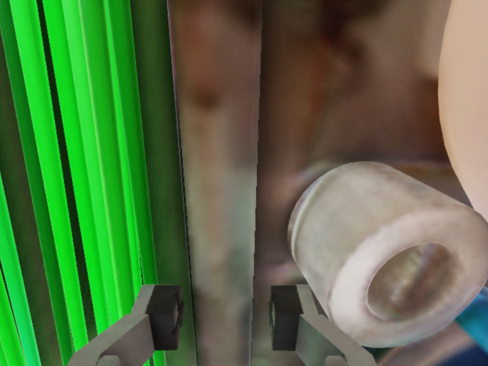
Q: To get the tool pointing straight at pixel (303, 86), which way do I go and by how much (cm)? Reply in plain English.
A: Just 3.0 cm to the right and 7.5 cm up.
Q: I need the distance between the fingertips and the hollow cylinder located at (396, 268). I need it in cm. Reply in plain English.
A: Distance is 7.7 cm.
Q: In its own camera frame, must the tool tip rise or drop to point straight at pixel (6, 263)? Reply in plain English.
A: It has to go up to point at pixel (6, 263).
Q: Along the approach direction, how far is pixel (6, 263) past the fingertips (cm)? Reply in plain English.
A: Around 0.5 cm to go.
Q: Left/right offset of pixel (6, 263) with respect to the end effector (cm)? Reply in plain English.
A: It comes to 8.7 cm to the left.
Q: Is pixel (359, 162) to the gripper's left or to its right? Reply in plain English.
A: Going by the photo, right.
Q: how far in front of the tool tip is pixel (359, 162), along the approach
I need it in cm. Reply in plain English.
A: I'd say 3.3 cm.
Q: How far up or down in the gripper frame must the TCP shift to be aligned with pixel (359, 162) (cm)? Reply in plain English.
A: About 4.4 cm up.
